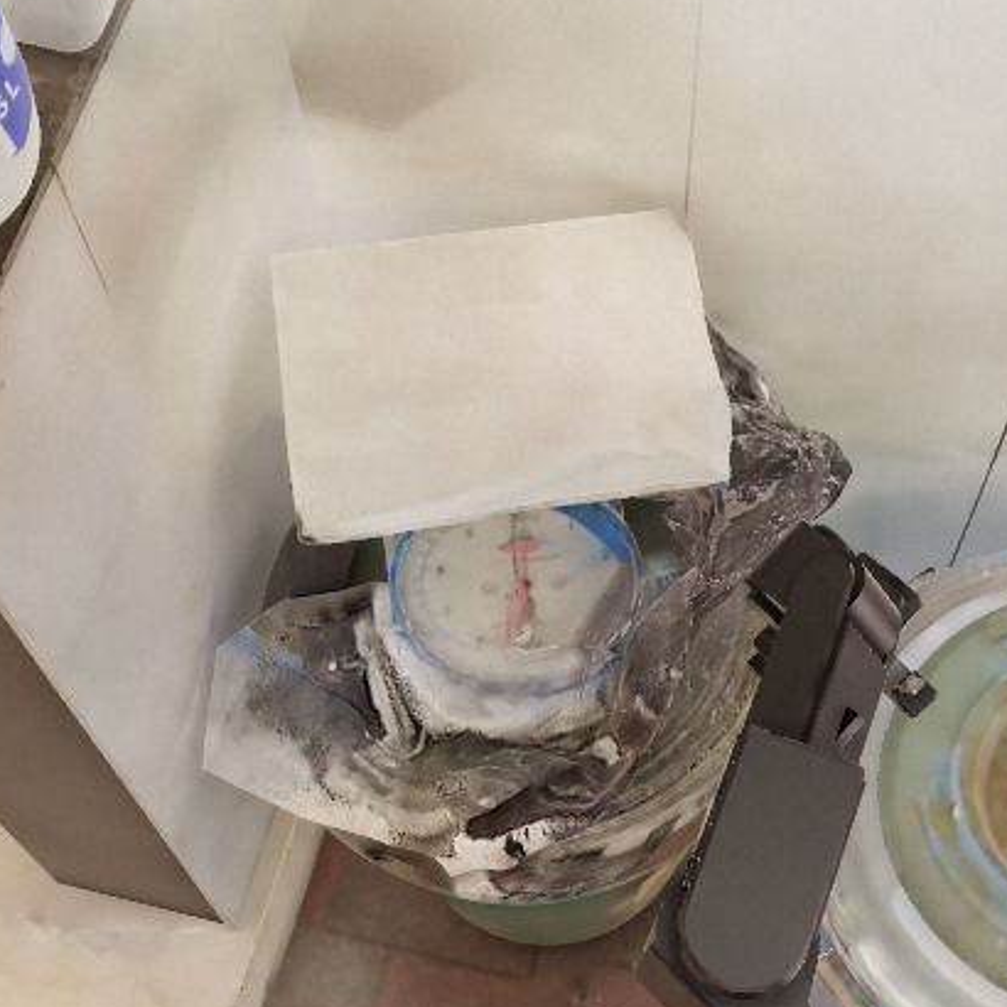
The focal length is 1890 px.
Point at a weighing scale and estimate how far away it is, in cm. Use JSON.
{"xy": [435, 404], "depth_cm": 136.2}
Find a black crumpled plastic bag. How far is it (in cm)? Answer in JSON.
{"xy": [526, 762], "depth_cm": 151.0}
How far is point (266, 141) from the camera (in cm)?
141.1
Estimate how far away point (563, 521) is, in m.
1.442
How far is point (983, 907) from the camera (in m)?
1.446
